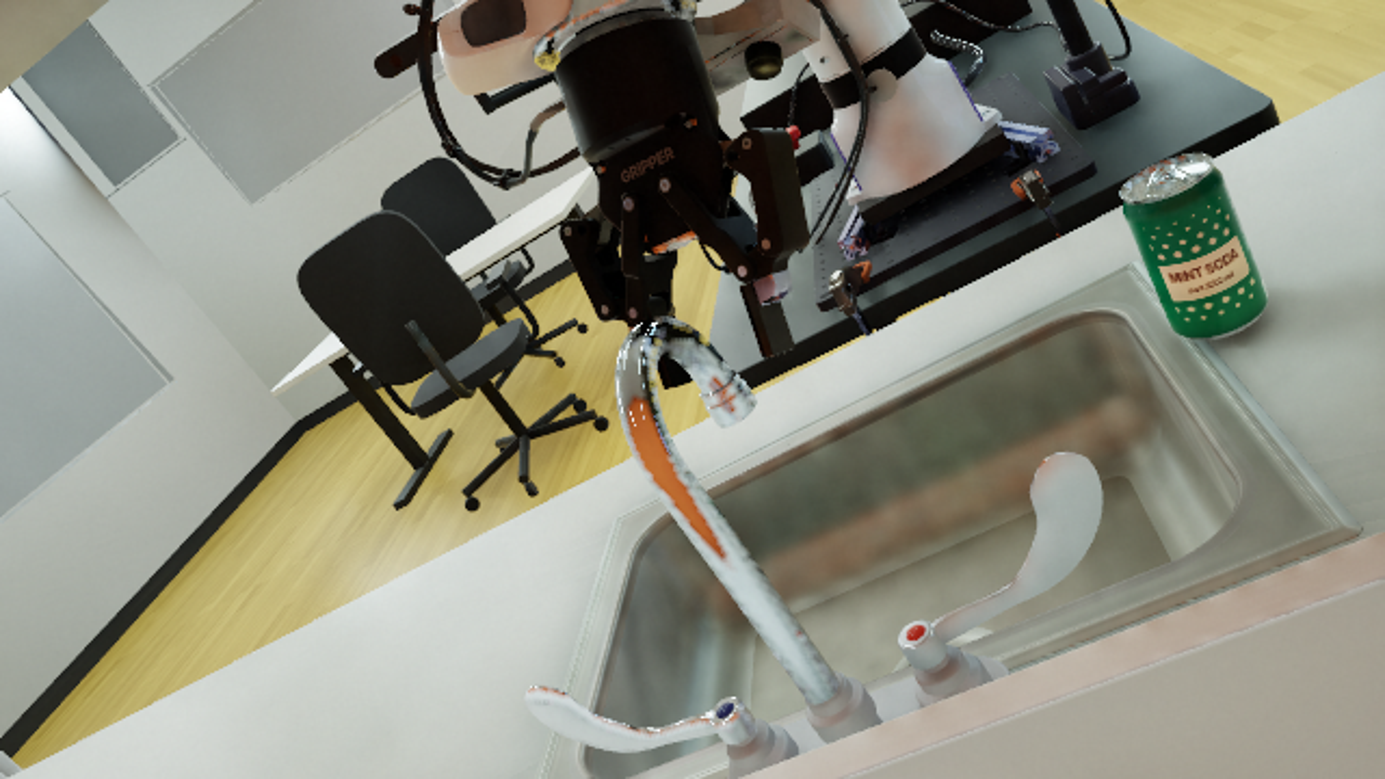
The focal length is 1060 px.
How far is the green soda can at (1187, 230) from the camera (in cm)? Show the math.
True span ≈ 11.2 cm
Edge pixels: (1160, 162), (1229, 335)
Span in the image = sqrt((1229 - 1160)^2 + (335 - 162)^2) = 186 px
Depth = focal length * true span / span in the image = 1060 * 11.2 / 186 = 63.8 cm
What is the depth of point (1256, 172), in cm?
80.1
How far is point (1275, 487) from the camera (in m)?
0.518
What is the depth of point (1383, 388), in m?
0.534
